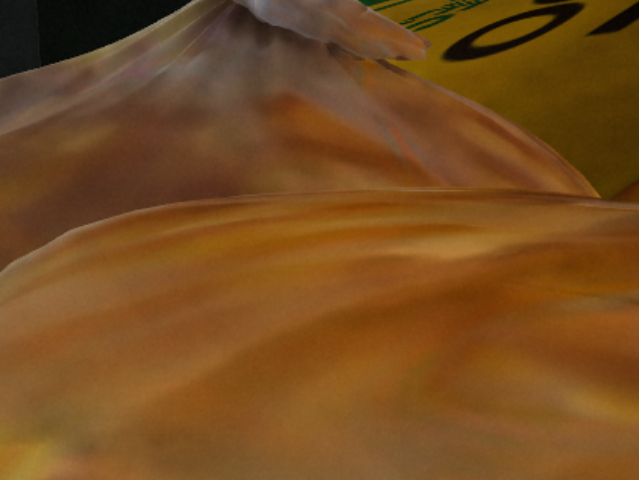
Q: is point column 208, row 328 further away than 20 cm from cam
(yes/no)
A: Yes.
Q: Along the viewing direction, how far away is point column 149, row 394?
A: Roughly 54.1 cm.
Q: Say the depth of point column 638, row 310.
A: Roughly 54.8 cm.
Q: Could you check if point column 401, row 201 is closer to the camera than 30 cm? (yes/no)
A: No.
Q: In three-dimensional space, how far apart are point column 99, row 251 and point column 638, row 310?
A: Roughly 8.3 cm.
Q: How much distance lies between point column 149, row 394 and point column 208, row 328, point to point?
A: Roughly 1.4 cm.
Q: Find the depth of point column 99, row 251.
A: Roughly 59.6 cm.
